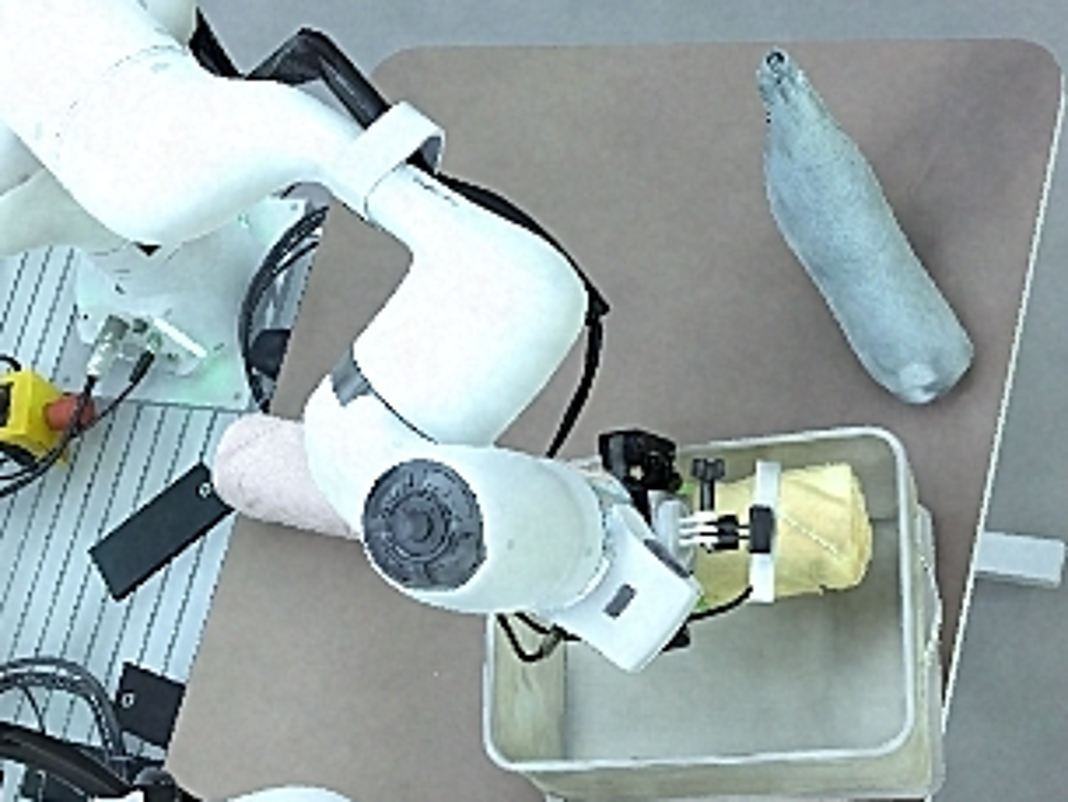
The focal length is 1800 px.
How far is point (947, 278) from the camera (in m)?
1.344
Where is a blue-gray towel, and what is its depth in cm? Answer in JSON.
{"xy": [803, 169], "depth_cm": 125.5}
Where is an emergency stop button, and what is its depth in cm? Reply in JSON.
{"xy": [12, 415], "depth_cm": 178.7}
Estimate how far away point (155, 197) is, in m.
1.047
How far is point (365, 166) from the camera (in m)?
0.993
